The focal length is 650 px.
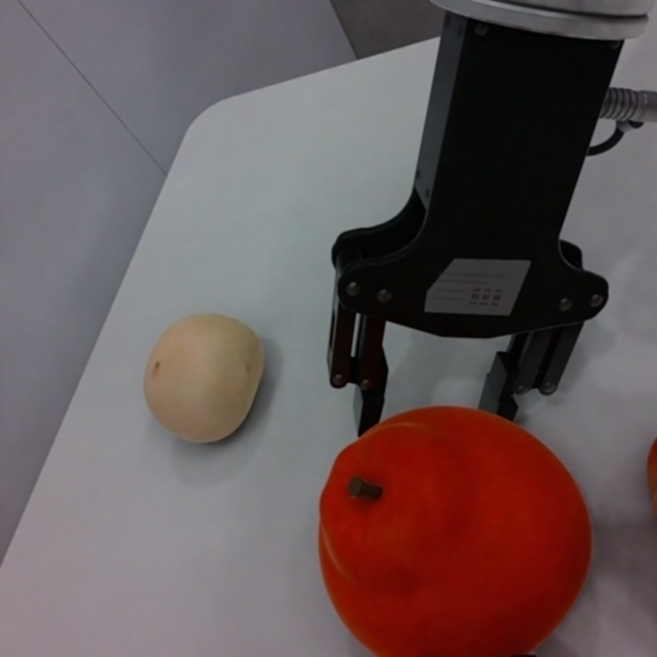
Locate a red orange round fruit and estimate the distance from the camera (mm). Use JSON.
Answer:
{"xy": [433, 520], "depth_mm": 173}

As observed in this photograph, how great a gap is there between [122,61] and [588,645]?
17.56 inches

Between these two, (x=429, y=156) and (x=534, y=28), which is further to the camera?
(x=429, y=156)

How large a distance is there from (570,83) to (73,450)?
1.028ft

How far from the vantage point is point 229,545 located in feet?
0.944

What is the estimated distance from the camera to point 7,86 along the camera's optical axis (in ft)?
1.218

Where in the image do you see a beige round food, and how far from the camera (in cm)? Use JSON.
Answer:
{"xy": [212, 348], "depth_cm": 29.2}

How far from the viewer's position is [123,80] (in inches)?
17.99

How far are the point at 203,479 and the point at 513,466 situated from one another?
6.80 inches

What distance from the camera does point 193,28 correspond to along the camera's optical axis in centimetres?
53.6

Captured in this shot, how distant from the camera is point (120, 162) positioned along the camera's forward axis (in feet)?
1.468

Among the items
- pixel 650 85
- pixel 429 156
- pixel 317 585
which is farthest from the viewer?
pixel 650 85

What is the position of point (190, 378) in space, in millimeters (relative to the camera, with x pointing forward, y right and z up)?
(287, -61, -22)

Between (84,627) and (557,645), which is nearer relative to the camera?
(557,645)

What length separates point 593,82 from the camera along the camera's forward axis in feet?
0.560

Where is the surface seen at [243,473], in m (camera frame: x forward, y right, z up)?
(0.306, -0.040, -0.069)

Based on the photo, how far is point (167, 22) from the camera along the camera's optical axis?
50.7 cm

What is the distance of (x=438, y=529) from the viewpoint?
6.83 inches

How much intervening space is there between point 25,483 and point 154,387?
125 mm
